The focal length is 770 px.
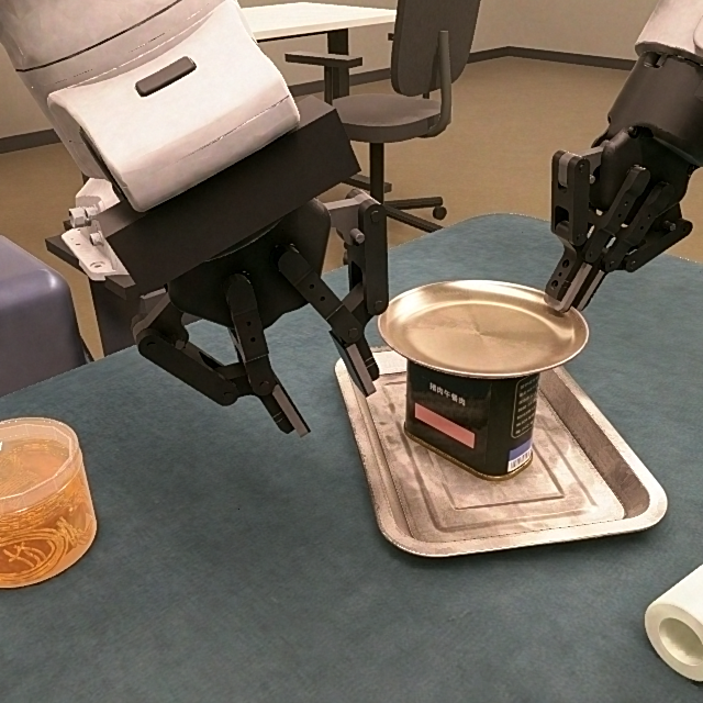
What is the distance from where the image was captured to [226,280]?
1.145 feet

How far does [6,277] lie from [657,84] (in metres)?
0.639

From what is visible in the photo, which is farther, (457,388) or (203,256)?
(457,388)

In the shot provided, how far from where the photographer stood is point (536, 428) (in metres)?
0.589

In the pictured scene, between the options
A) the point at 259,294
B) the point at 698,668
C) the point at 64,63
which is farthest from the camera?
the point at 698,668

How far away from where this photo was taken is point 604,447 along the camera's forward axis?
1.802 feet

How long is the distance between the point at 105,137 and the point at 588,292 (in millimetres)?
380

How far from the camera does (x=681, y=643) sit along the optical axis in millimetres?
404

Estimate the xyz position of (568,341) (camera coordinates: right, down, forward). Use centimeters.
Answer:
(14.5, -0.7, 51.4)

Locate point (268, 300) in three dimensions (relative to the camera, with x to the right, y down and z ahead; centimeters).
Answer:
(-3.9, -2.4, 36.5)

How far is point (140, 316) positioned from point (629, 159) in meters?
0.330

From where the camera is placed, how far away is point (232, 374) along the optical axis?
385mm

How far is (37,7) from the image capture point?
0.256 meters

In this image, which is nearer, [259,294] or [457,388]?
[259,294]

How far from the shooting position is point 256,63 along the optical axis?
9.86 inches

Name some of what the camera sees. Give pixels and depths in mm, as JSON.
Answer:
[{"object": "round metal plate", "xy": [455, 321], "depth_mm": 546}]

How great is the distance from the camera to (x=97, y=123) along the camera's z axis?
0.253m
